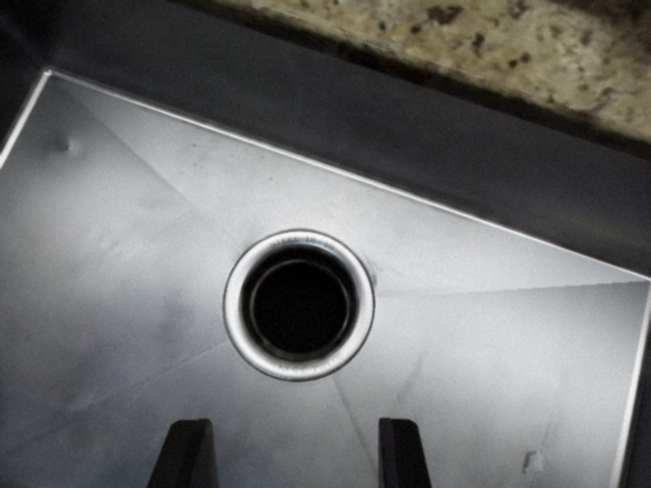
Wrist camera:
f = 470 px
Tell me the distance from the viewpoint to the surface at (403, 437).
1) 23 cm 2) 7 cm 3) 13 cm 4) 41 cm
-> 2) 7 cm
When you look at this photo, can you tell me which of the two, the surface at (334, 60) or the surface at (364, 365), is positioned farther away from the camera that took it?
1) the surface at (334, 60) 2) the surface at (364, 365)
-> 2) the surface at (364, 365)
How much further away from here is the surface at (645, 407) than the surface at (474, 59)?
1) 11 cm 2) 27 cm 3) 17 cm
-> 1) 11 cm
